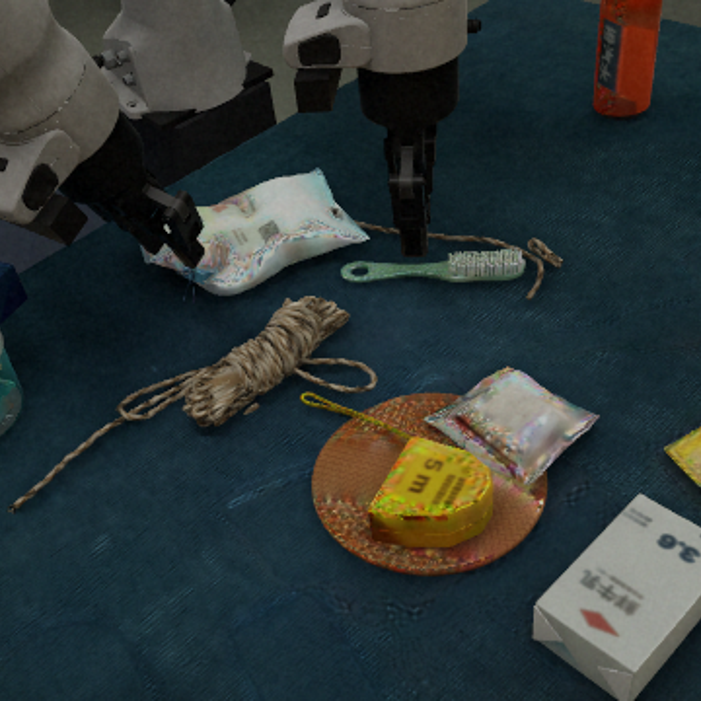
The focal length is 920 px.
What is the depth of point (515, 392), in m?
0.657
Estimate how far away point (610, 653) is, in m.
0.495
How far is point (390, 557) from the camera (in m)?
0.601
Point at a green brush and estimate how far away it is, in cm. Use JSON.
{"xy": [481, 265], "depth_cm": 78.7}
